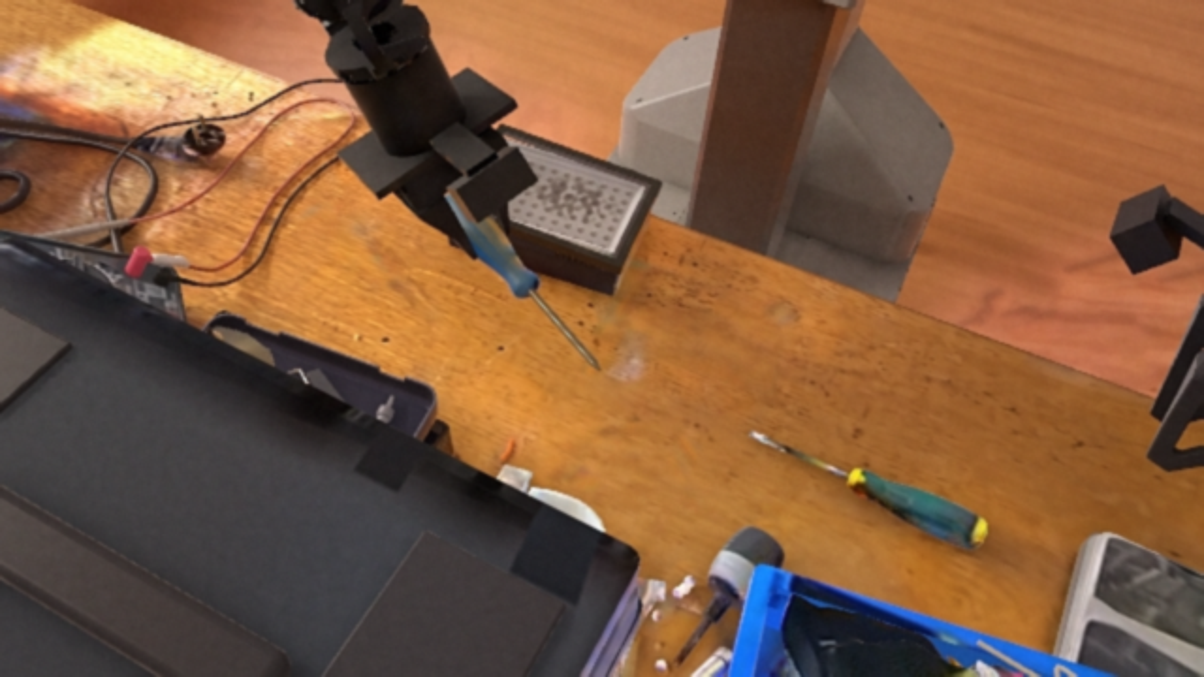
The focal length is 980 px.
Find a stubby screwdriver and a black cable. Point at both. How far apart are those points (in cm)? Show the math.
Stubby screwdriver: at (755, 544), depth ≈ 60.2 cm
Black cable: at (192, 138), depth ≈ 80.9 cm
Difference across the image ≈ 52.1 cm
Depth difference = 80.9 - 60.2 = 20.7 cm
Straight-line distance = √(difference across the image² + depth difference²) = √(52.1² + 20.7²) = 56.1 cm
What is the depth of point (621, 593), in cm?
39.1
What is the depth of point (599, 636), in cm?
38.0
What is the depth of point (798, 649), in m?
0.52
